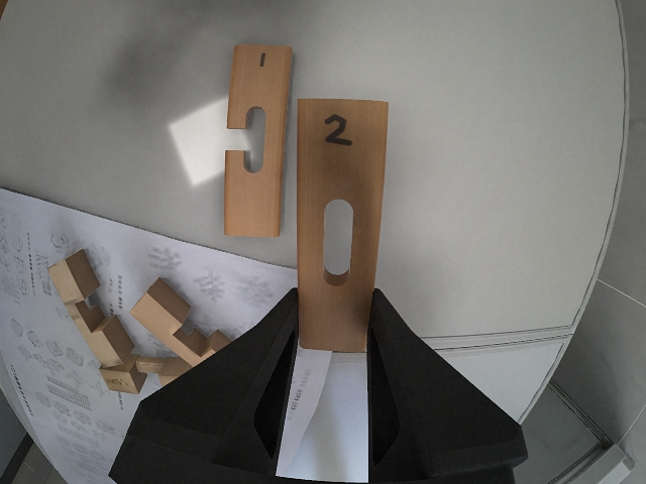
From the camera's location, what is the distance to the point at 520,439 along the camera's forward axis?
0.034m

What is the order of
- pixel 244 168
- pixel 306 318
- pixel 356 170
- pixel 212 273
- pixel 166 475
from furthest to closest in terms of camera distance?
pixel 212 273 > pixel 244 168 > pixel 306 318 > pixel 356 170 > pixel 166 475

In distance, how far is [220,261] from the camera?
0.149m

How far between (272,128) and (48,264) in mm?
166

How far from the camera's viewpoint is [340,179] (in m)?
0.088

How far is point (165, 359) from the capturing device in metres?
0.158

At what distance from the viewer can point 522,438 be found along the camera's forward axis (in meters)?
0.035

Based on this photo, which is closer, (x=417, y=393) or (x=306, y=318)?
(x=417, y=393)

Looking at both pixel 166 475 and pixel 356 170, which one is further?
pixel 356 170

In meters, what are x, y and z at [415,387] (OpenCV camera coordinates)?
(0.018, 0.028, 0.051)

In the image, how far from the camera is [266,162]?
0.130 metres

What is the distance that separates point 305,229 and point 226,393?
0.189ft

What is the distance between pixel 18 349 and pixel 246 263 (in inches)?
9.12

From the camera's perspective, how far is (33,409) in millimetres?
162

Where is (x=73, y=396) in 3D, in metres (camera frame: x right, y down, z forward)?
(-0.212, 0.132, 0.163)

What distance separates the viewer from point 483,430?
0.123 feet

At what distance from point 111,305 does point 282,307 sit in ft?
0.426
